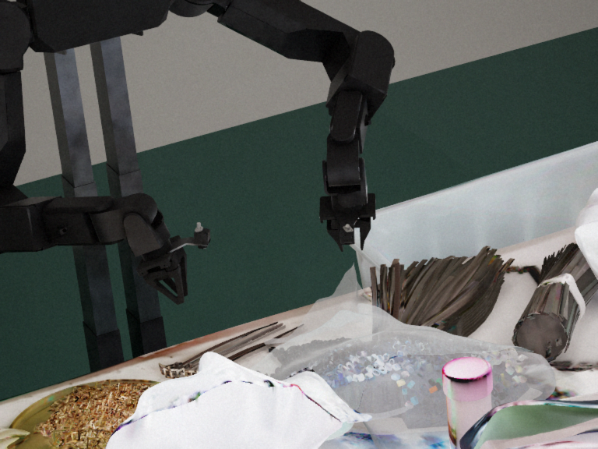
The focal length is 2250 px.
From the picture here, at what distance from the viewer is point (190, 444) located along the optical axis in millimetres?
3409

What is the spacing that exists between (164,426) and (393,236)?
4.545 ft

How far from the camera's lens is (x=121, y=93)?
14.203ft

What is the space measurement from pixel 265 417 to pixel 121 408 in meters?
0.473

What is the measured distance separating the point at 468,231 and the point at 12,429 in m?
1.281

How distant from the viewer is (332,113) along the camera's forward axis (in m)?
4.146

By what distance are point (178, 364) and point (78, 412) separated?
0.737ft

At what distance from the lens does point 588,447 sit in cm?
334.7

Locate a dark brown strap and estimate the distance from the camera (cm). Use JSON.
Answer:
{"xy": [395, 311], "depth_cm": 411.3}

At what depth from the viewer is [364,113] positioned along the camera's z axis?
4.153 metres

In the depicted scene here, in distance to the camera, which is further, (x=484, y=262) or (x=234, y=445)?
(x=484, y=262)

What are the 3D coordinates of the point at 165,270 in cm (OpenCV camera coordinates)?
(-23.7, 8.2, 399.7)

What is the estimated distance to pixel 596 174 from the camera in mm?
4822

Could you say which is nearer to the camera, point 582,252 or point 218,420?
point 218,420

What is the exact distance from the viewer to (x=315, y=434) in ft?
11.645

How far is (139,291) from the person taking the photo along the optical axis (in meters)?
4.498

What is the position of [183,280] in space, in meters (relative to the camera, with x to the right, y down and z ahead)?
(-0.209, 0.100, 4.055)

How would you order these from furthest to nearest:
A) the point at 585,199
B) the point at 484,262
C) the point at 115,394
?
the point at 585,199, the point at 484,262, the point at 115,394
